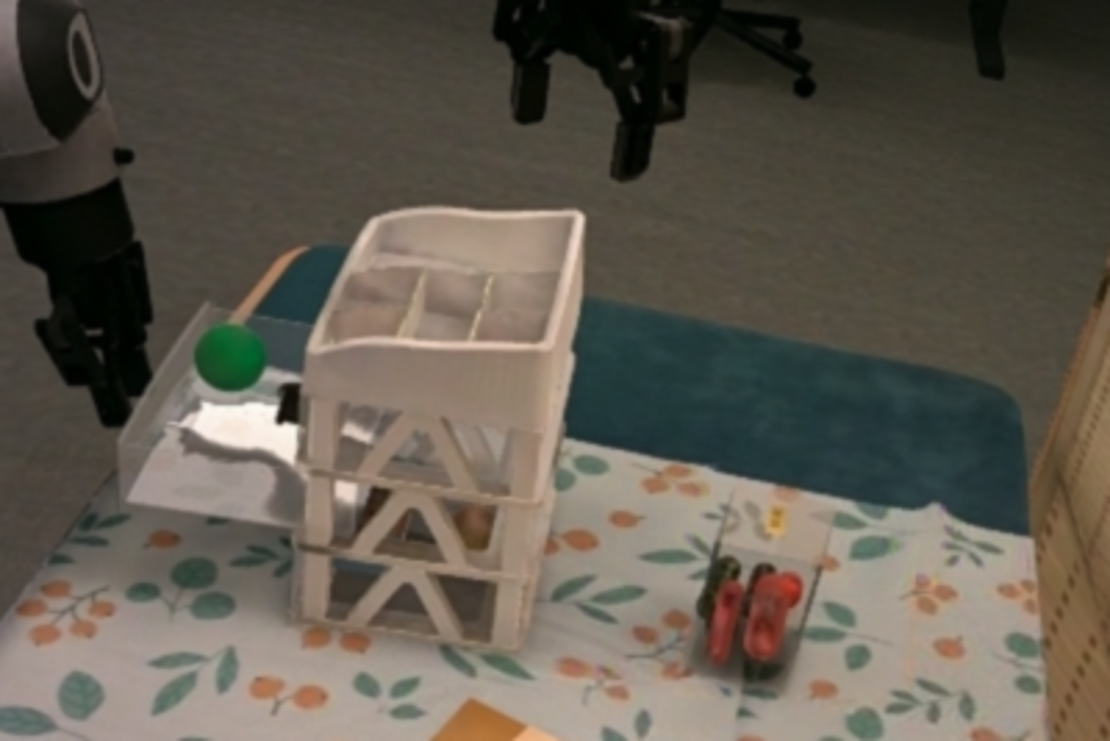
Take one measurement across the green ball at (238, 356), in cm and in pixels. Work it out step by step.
True span ≈ 5.0 cm
Edge pixels: (194, 356), (266, 356)
Span in the image = 266 − 194 = 72 px
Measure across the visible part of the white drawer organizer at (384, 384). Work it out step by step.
True span ≈ 29.2 cm
Edge pixels: (152, 375), (563, 435)
Span in the image = √((563 − 152)² + (435 − 375)²) = 415 px
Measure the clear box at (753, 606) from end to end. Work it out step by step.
True span ≈ 14.1 cm
Edge pixels: (732, 682), (786, 491)
Span in the image = √((786 − 732)² + (682 − 491)²) = 198 px
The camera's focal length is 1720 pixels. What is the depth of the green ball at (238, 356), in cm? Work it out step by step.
Distance from the camera = focal length × true span / span in the image = 1720 × 5.0 / 72 = 119.4 cm
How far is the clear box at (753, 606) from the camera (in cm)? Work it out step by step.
Distance from the camera = focal length × true span / span in the image = 1720 × 14.1 / 198 = 122.5 cm
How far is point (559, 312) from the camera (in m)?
1.11
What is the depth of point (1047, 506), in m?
1.74
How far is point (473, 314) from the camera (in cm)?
119.0
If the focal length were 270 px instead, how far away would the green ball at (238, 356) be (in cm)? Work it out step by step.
Distance from the camera = focal length × true span / span in the image = 270 × 5.0 / 72 = 18.8 cm
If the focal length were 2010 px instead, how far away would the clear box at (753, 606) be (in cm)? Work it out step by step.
Distance from the camera = focal length × true span / span in the image = 2010 × 14.1 / 198 = 143.1 cm
